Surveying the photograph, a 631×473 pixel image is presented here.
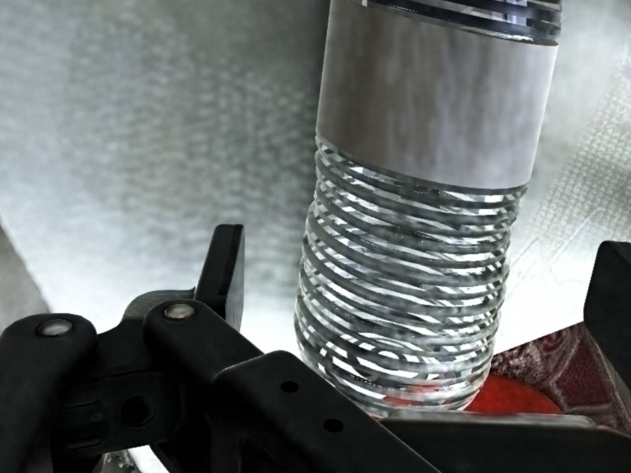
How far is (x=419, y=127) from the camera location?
0.617 ft

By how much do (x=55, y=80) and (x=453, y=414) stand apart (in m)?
0.184

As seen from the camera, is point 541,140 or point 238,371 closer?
point 238,371

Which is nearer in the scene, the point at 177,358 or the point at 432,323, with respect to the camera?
the point at 177,358

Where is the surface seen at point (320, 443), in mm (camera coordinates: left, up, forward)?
(-1, -24, 82)

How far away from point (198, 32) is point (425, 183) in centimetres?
9.5

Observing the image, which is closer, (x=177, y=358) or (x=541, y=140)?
(x=177, y=358)

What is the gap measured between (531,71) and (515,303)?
131 millimetres

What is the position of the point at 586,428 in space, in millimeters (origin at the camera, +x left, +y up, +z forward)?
(-37, -26, 97)

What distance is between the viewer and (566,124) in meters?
0.267

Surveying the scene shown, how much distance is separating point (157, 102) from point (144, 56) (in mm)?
16

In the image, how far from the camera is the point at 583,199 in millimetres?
282

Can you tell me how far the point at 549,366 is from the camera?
502 mm

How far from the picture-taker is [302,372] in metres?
0.094

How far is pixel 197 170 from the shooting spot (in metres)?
0.249

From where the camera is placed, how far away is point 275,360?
9.7 cm

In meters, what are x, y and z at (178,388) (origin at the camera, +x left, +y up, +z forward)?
(0.022, -0.024, 0.112)

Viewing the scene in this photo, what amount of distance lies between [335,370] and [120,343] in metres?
0.113

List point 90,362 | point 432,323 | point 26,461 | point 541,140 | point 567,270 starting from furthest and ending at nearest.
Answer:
point 567,270, point 541,140, point 432,323, point 90,362, point 26,461

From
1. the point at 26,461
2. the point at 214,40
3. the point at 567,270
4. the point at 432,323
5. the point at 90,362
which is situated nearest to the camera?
the point at 26,461

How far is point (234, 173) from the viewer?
252 mm

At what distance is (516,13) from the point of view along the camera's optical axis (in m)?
0.182

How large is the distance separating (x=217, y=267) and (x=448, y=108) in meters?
0.086
